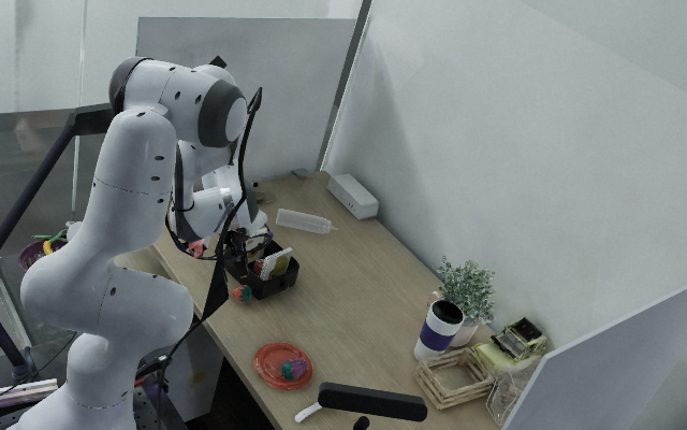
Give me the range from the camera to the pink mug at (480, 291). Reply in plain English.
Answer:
1.68 m from the camera.
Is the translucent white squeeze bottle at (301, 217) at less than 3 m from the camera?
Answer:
Yes.
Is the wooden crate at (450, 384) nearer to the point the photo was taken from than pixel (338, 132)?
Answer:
Yes.
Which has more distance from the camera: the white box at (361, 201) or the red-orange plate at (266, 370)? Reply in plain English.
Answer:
Looks like the white box.
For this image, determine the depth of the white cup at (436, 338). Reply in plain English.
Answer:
Roughly 1.60 m.
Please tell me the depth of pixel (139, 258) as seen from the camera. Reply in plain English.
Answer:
Around 1.93 m.
